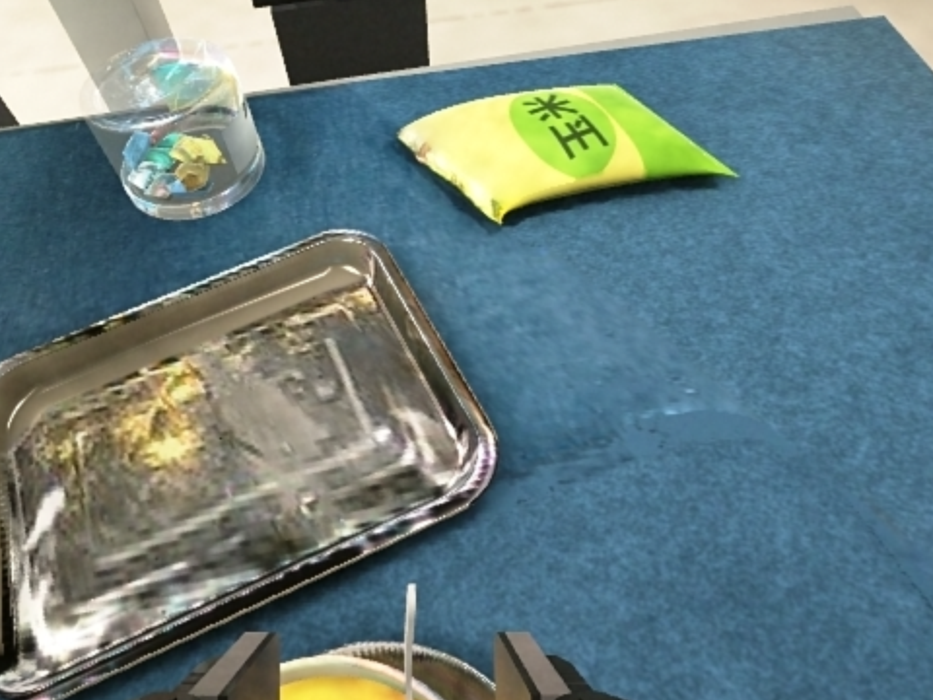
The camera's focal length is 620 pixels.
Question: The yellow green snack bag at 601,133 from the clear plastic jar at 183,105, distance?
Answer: ~0.257 m

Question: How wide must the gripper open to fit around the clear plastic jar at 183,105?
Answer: ~0.094 m

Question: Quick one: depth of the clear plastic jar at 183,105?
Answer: ~0.373 m

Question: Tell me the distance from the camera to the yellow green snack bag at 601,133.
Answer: ~0.386 m

